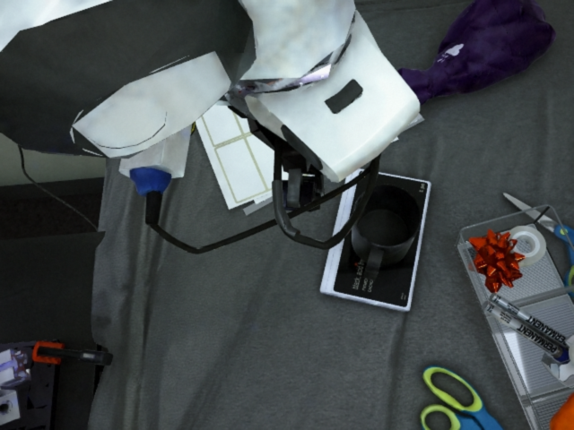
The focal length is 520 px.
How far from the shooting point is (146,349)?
0.709 meters

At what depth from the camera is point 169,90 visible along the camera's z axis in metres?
0.202

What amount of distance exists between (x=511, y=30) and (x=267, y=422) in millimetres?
647

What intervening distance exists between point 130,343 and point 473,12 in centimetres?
68.4

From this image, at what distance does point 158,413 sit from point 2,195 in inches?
48.00

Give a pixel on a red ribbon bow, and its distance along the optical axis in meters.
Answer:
[496, 263], 0.650 meters

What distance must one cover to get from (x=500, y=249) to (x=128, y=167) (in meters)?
0.510

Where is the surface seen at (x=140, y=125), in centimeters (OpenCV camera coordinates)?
(-6.1, -3.7, 21.4)

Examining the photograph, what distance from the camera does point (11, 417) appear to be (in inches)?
26.58

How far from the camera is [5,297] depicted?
0.754 meters

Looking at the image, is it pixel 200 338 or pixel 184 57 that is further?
pixel 200 338

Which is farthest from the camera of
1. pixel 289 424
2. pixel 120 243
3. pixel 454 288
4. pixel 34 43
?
pixel 120 243

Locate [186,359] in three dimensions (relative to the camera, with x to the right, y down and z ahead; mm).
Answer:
(-137, 197, 701)

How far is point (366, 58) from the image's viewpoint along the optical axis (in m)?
0.276

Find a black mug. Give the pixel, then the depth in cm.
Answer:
[387, 214], 69.7 cm

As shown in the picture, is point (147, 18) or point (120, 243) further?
point (120, 243)

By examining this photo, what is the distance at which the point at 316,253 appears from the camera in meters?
0.738

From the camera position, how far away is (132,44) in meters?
0.184

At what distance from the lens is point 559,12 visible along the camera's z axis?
85.0 cm
